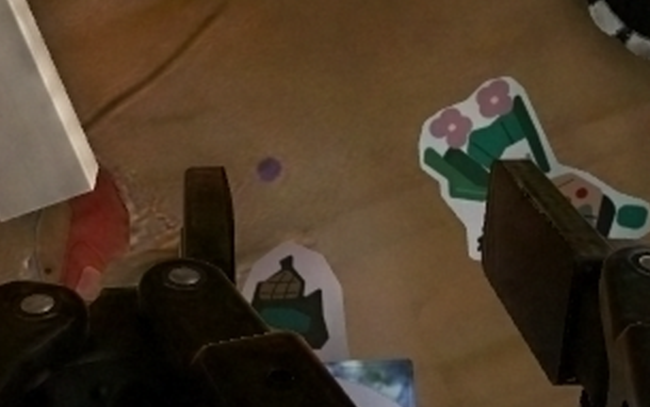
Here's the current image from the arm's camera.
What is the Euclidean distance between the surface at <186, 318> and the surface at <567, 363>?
Around 2.4 inches.
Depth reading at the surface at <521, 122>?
Around 9.7 inches.
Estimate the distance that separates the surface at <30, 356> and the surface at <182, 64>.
Around 5.2 inches.
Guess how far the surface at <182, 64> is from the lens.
Around 9.0 inches.
